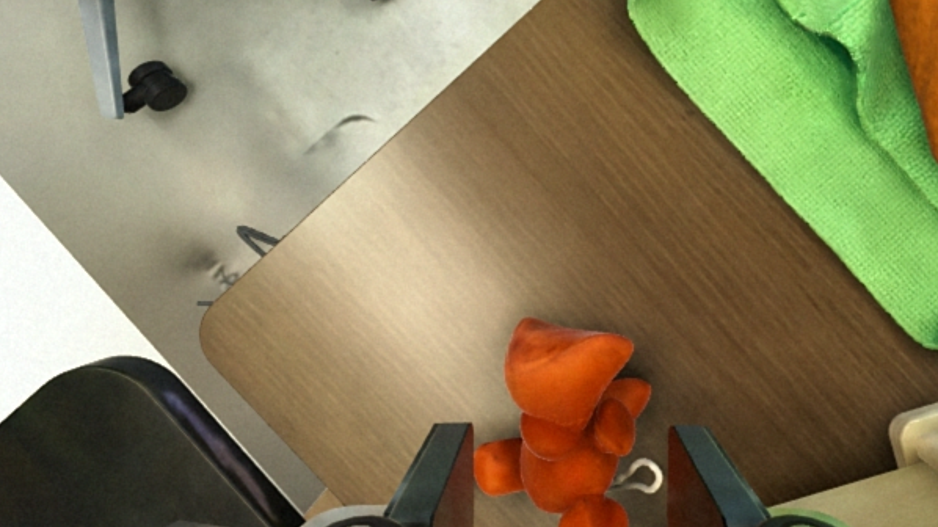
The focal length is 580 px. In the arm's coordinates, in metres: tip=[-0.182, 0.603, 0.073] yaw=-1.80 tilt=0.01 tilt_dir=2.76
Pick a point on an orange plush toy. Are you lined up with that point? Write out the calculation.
Orange plush toy: pixel (562, 455)
Going straight down, the gripper lands at: (565, 378)
Offset right in the image ≈ -0.001 m
Offset up in the image ≈ -0.028 m
Image right, in the arm's axes = (cos(yaw), sin(yaw)) = (cos(-1.80), sin(-1.80)) = (-0.227, -0.974)
Image up, in the arm's axes = (-sin(yaw), cos(yaw)) = (0.974, -0.227)
Move = offset right × image right + offset up × image up = -0.001 × (-0.227, -0.974) + (-0.028) × (0.974, -0.227) = (-0.027, 0.007) m
Goal = tip + move = (-0.182, 0.603) + (-0.027, 0.007) = (-0.209, 0.610) m
Distance to move = √((-0.027)² + 0.007²) = 0.028 m
Lined up (within 0.02 m)? 0.028 ≥ 0.02, so no
